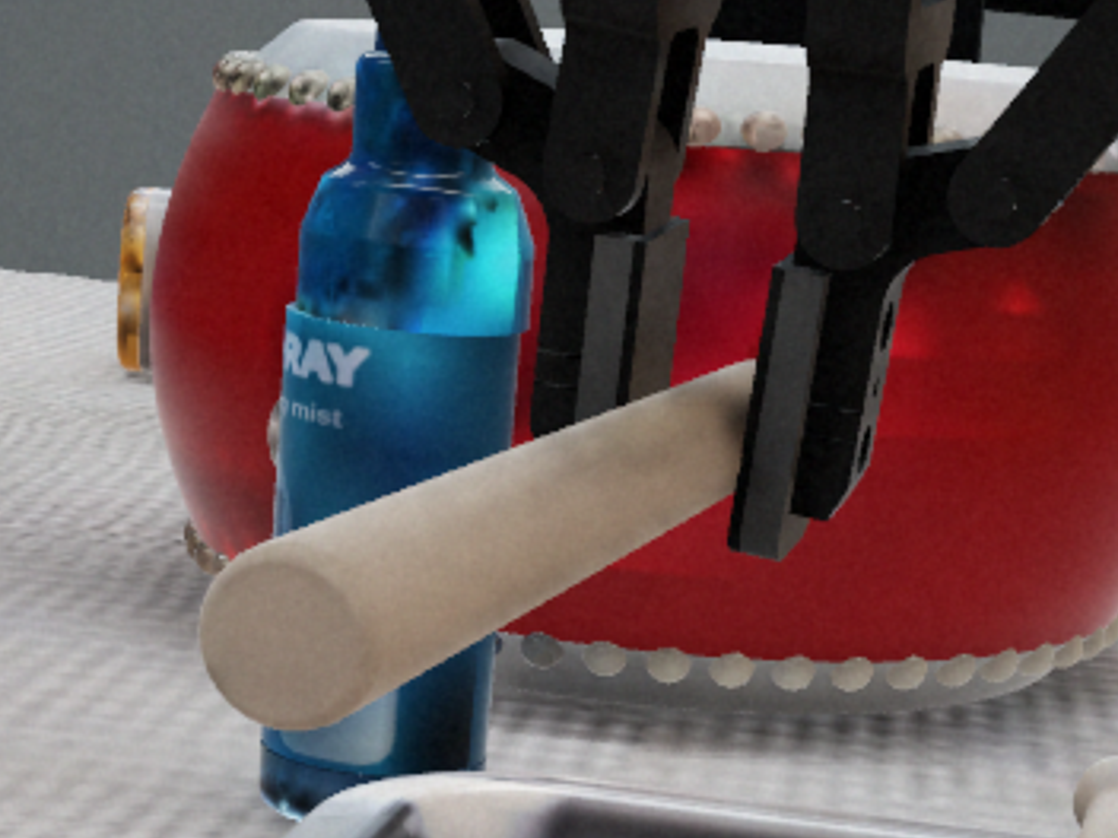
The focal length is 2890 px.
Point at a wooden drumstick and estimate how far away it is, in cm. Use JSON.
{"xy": [287, 661], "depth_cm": 23.1}
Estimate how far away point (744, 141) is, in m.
0.549
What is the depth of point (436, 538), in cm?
25.0
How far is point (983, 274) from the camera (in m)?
0.563
